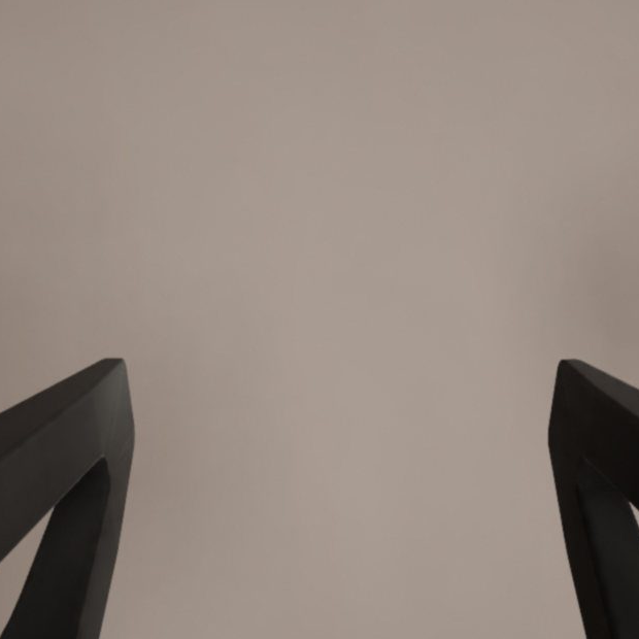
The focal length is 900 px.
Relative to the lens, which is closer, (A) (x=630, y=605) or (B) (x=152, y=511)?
(A) (x=630, y=605)

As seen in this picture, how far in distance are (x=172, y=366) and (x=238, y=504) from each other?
5.7cm

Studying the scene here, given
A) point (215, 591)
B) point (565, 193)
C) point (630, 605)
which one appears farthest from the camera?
point (565, 193)

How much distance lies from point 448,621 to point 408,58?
21.8cm

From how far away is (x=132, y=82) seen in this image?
1.145 feet

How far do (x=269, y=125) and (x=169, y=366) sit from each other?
101 millimetres

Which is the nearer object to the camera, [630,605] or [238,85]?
[630,605]

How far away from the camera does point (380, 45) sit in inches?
14.05

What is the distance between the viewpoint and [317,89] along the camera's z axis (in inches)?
13.92

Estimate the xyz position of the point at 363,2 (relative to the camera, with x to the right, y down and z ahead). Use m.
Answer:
(0.018, -0.127, 0.358)

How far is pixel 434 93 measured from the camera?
0.356 meters

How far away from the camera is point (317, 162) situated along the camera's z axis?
1.151 ft

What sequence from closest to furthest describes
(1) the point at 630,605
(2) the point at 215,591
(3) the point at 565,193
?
1. (1) the point at 630,605
2. (2) the point at 215,591
3. (3) the point at 565,193

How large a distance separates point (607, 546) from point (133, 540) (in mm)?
252

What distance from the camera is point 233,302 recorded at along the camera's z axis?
0.344 metres

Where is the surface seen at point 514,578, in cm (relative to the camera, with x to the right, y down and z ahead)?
(7.4, 9.8, 34.1)

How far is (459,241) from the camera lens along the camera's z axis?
352 mm

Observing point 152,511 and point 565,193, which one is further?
point 565,193

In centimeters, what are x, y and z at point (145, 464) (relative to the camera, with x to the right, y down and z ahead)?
(-6.4, 5.4, 33.6)

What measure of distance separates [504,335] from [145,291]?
0.456ft

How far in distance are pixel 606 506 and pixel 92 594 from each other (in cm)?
6.4

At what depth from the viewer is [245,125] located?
1.149 ft

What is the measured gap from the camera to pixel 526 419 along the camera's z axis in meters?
0.347
